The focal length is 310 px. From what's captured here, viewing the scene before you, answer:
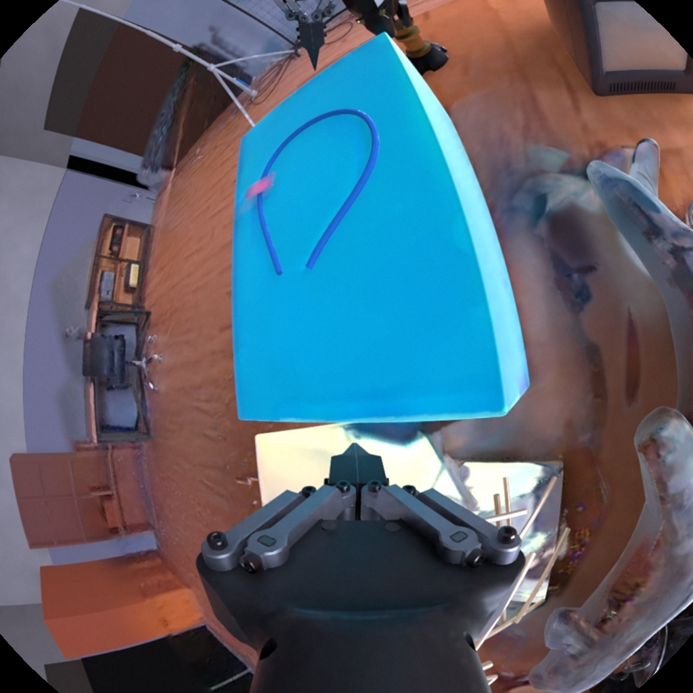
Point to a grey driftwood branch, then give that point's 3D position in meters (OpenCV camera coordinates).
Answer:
(656,244), at (0.231, -0.076, 0.139)

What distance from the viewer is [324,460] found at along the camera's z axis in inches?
7.80

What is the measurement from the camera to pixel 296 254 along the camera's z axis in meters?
0.220

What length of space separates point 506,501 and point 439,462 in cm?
8.5

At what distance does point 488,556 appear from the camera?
0.211 ft

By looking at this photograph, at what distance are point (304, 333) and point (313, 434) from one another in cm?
7.0

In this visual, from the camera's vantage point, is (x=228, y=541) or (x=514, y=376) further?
(x=514, y=376)

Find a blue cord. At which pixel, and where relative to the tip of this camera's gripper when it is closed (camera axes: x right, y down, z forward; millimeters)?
(340, 214), offset (-9, -146, 10)

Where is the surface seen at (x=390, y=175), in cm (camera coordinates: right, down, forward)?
(2.8, -10.7, 17.4)

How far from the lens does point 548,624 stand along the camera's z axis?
0.167 meters

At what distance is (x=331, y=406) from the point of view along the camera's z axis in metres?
0.190

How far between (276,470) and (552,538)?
0.848 feet

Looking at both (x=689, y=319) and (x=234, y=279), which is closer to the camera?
(x=689, y=319)

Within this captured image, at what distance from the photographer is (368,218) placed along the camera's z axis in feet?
0.598

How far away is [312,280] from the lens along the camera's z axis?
0.682 feet

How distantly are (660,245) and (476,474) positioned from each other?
25.7 centimetres

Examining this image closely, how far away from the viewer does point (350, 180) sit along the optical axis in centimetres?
19.3

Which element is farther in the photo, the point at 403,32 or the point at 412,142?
the point at 403,32

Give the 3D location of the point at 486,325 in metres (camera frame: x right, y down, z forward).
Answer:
(0.066, -0.010, 0.136)
